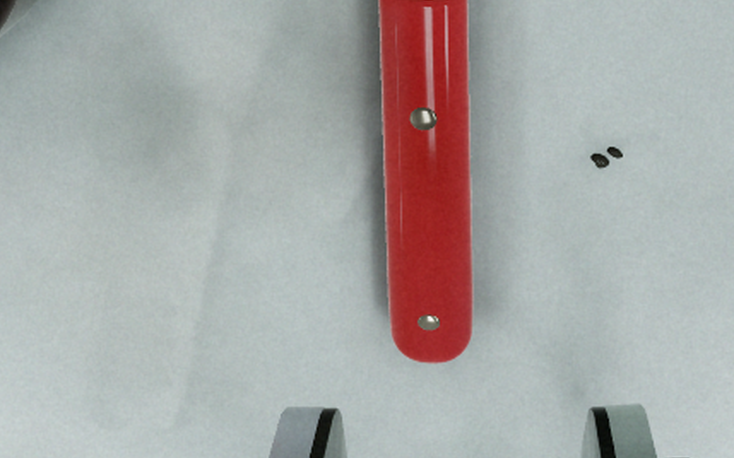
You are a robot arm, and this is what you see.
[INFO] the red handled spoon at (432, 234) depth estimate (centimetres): 13.6
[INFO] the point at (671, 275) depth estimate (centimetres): 15.3
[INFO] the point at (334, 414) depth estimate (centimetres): 9.8
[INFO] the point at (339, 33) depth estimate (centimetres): 12.3
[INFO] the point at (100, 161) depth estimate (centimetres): 14.7
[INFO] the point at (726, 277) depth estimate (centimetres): 15.2
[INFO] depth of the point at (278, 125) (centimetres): 13.7
